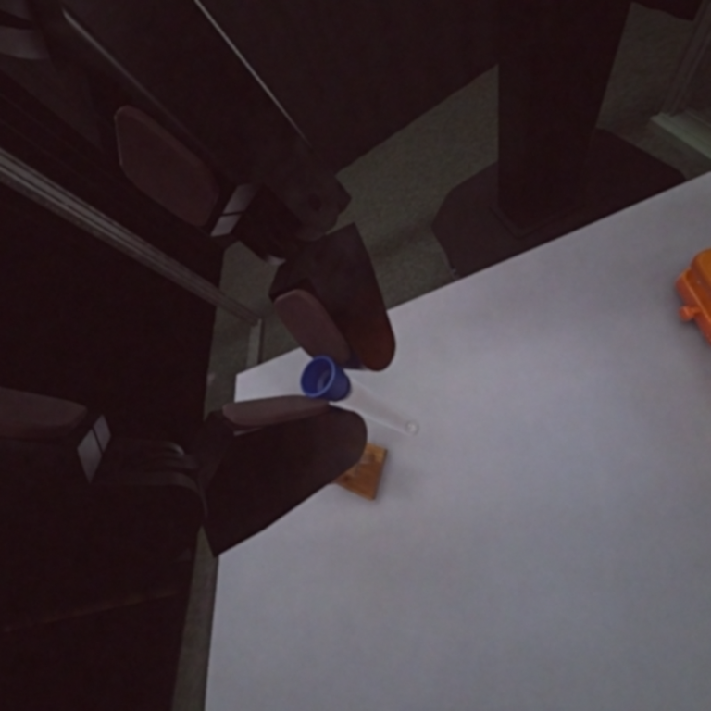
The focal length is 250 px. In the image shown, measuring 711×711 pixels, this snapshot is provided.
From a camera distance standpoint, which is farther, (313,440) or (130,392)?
(130,392)

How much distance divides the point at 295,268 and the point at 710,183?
507 mm

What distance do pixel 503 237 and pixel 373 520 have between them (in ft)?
2.667

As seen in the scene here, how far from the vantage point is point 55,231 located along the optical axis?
1.178 m

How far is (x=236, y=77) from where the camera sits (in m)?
0.062

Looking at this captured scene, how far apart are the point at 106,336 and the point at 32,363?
0.904 feet

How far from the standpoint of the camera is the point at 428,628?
0.869ft

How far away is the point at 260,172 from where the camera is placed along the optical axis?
0.066 metres

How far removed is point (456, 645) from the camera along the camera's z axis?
0.251 metres

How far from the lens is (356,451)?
0.089 metres

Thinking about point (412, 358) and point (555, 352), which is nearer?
point (555, 352)

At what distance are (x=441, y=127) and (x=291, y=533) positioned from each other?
79.46 inches

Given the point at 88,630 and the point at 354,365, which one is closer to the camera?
the point at 354,365

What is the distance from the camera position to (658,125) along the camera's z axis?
2.916 feet

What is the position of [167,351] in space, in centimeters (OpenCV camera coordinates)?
(-108.2, -2.4, 145.2)

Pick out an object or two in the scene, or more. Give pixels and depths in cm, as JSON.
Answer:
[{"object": "blue capped test tube", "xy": [362, 401], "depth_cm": 11.0}]

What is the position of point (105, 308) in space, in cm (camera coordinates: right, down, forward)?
(-125.2, -23.4, 126.4)

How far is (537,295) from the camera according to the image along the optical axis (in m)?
0.335
